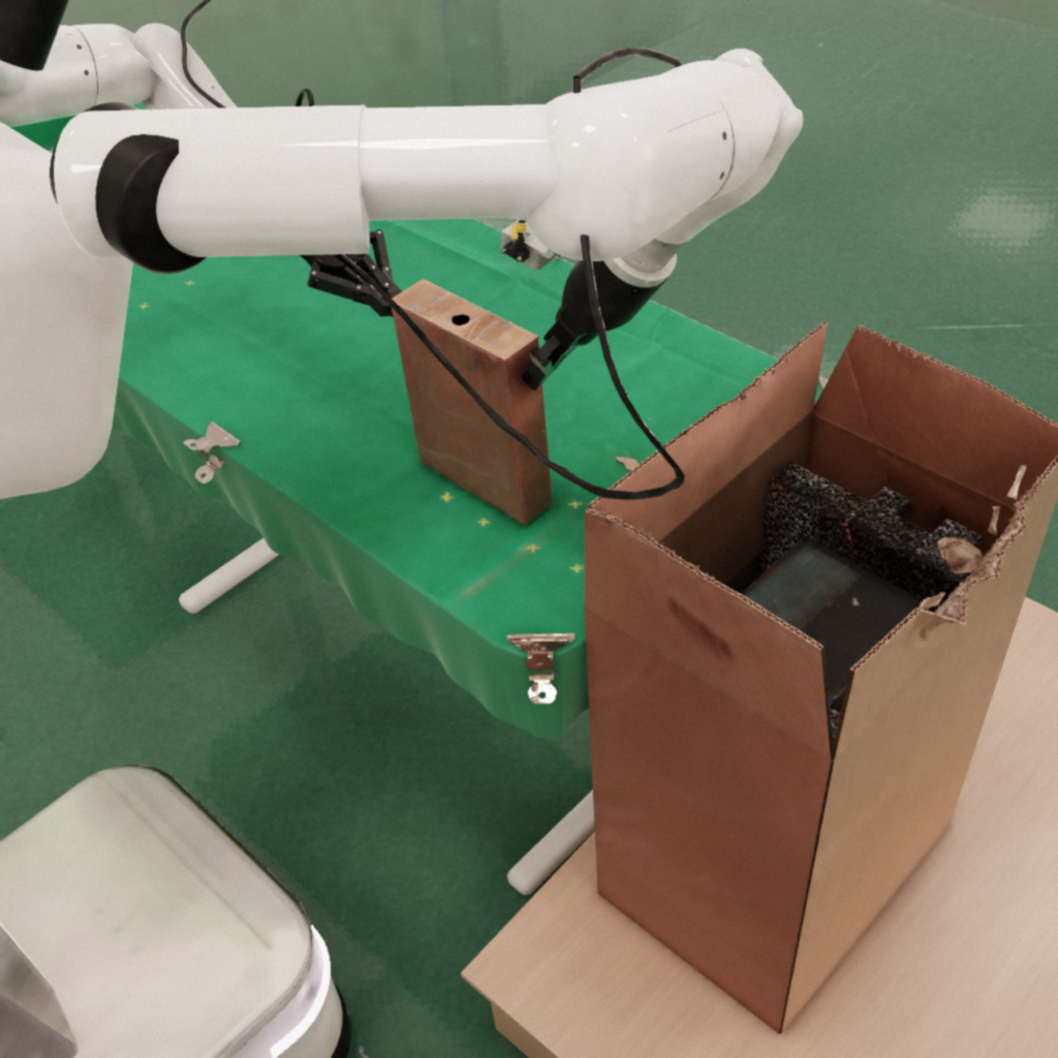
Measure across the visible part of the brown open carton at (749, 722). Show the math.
Actual span ≈ 81.7 cm
Endpoints: (674, 952), (878, 332)
Span in pixels = √((878 - 674)² + (952 - 332)²) = 653 px
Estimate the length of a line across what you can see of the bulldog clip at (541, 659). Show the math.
Actual span ≈ 7.5 cm
Endpoints: (541, 633), (541, 703)
Span in pixels = 703 - 633 = 70 px
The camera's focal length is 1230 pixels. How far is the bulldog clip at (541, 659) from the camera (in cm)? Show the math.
Distance = focal length × actual span / span in pixels = 1230 × 7.5 / 70 = 131.8 cm
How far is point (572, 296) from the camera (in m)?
1.15
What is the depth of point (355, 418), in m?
1.61
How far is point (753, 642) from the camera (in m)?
1.11
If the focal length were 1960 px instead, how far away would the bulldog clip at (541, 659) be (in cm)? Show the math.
Distance = focal length × actual span / span in pixels = 1960 × 7.5 / 70 = 210.0 cm
